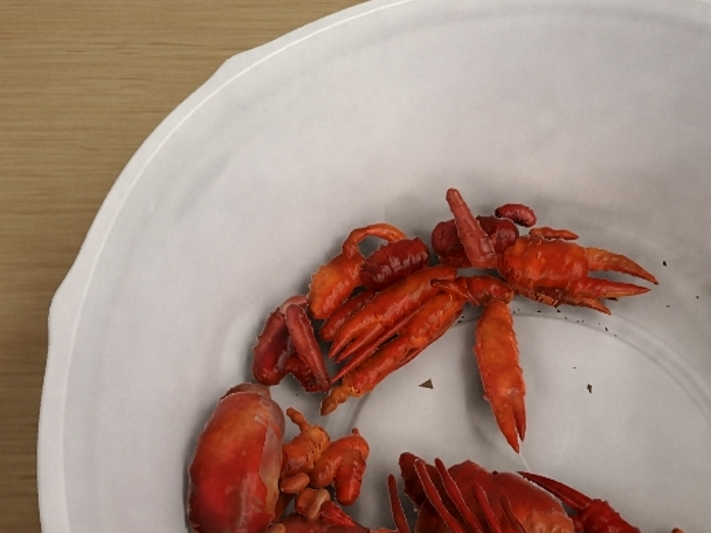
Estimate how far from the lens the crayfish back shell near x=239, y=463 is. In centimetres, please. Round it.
24
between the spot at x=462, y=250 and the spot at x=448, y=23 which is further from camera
spot at x=462, y=250
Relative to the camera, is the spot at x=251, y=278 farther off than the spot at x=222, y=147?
yes
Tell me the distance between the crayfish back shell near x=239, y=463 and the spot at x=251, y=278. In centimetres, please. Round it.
6
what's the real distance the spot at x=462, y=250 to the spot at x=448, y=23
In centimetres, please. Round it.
7
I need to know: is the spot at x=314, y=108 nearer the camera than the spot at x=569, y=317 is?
yes
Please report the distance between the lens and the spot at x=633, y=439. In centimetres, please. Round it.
27
